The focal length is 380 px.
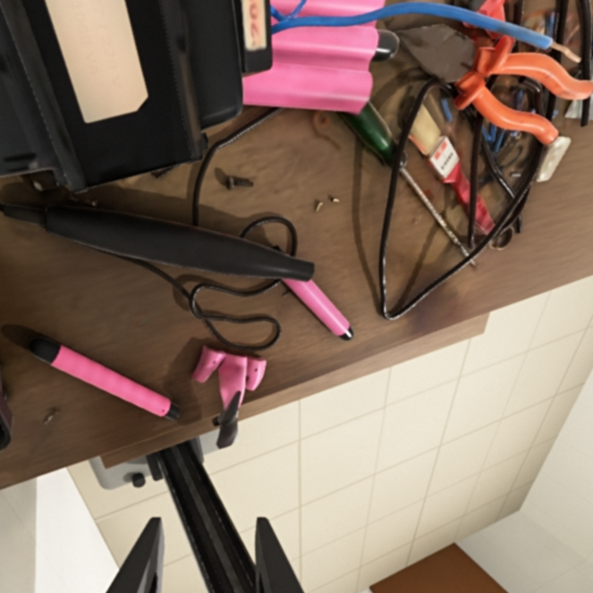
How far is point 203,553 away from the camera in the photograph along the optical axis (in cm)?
60.8

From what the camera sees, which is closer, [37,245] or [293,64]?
[37,245]

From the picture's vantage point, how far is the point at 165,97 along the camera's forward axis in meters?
0.19

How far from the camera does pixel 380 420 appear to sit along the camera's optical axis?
5.942 ft

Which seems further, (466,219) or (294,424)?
(294,424)

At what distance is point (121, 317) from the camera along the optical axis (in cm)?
31.5

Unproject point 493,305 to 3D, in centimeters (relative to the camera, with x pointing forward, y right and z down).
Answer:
(59.2, 25.4, 3.3)

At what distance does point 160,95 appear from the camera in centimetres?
19.1

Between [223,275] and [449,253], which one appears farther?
[449,253]

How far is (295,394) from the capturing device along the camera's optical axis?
575mm

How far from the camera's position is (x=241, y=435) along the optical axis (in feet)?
4.56

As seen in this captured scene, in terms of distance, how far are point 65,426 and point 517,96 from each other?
1.778ft

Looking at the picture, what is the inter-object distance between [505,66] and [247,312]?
28.8 centimetres

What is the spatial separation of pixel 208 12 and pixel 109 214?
0.433ft

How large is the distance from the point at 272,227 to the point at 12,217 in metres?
0.21

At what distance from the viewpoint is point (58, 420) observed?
0.990 ft

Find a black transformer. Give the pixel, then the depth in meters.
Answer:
[1, 19], 0.159 meters

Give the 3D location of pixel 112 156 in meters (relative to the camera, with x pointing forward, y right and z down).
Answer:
(0.183, -0.086, -0.059)
